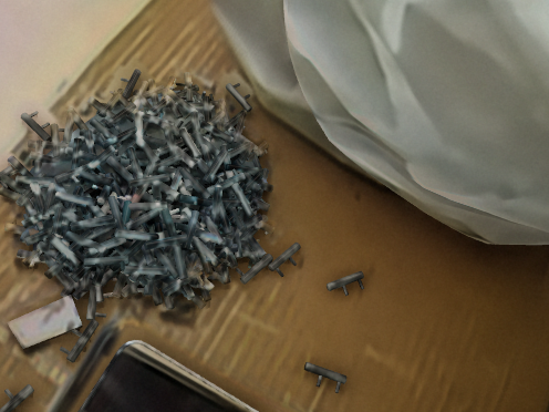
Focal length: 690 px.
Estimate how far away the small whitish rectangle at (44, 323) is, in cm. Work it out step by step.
Actual span: about 1.6 cm
Edges: (38, 308), (51, 339)
Span in the image = sqrt((51 - 38)^2 + (339 - 308)^2) = 34 px
Depth = focal length * actual span / span in the image = 690 * 1.6 / 34 = 32.5 cm
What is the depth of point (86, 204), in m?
0.36
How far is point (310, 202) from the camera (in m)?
0.40
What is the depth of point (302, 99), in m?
0.44
